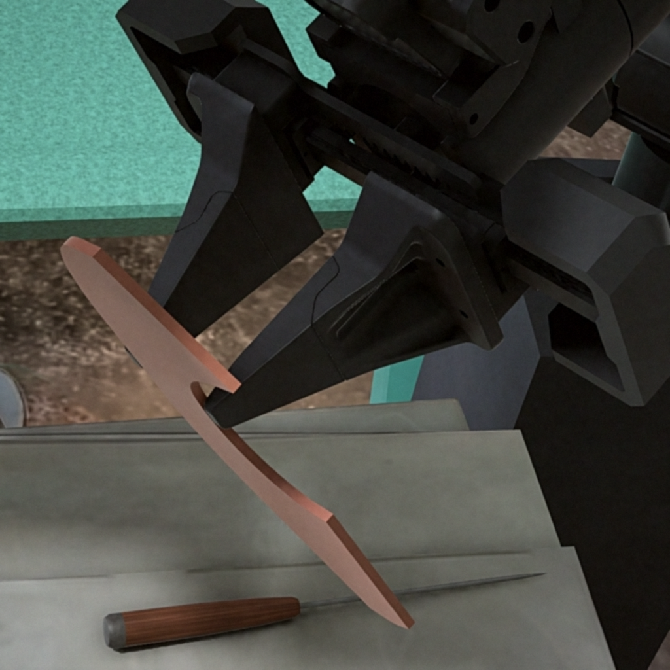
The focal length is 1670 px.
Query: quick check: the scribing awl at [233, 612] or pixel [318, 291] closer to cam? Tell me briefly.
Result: The nearer one is pixel [318, 291].
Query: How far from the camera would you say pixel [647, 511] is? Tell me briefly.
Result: Roughly 87.3cm from the viewpoint.
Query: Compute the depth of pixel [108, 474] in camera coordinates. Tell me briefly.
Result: The depth is 63.5cm.
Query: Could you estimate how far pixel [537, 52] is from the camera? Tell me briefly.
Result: Estimated at 44.2cm.
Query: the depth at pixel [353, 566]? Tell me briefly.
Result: 46.3cm or so.
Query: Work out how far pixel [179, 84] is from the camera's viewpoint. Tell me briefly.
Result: The camera is 50.9cm from pixel [179, 84].
